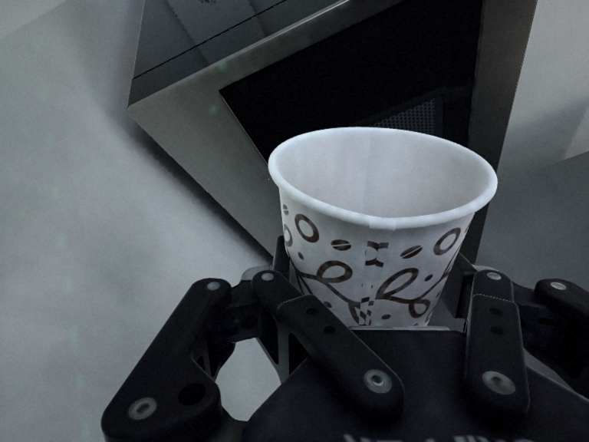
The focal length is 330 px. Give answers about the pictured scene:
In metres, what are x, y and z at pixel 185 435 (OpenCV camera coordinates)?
(-0.022, 0.044, 0.069)

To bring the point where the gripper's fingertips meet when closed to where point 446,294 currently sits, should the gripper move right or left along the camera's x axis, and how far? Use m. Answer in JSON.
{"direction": "right", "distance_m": 0.034}

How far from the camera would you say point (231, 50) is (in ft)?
0.700

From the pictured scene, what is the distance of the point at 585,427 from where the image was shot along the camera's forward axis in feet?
0.223

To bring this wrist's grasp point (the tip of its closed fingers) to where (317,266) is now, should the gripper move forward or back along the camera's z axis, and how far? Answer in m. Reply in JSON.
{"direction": "back", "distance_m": 0.052}

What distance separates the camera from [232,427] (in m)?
0.075

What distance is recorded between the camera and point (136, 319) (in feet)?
0.647

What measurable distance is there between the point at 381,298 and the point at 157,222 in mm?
194

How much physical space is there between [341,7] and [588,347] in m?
0.201

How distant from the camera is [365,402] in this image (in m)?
0.067

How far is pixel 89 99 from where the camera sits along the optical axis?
0.229 metres

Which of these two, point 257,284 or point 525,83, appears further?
point 525,83

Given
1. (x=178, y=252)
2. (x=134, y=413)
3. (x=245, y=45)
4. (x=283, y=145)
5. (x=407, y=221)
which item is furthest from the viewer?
(x=178, y=252)

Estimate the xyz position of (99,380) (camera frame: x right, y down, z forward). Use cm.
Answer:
(-9.4, 7.7, 16.0)

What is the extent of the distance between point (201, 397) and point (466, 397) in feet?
0.192

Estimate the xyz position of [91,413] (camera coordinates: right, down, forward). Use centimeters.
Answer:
(-9.2, 8.7, 15.0)

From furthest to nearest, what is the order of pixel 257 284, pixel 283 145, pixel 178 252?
pixel 178 252, pixel 283 145, pixel 257 284

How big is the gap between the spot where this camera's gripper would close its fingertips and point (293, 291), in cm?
7.0

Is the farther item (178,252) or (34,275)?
(178,252)

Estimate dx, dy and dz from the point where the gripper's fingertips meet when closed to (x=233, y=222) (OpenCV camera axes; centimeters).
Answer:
(-10.5, -1.2, 23.2)

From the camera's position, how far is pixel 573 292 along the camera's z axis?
0.356ft

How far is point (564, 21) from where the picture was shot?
25.27 inches

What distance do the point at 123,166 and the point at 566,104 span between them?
3.381 feet

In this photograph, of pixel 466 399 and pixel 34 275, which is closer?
pixel 466 399

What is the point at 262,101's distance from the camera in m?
0.241

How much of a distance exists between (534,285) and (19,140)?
0.811 meters

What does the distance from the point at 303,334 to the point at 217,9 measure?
0.257 metres
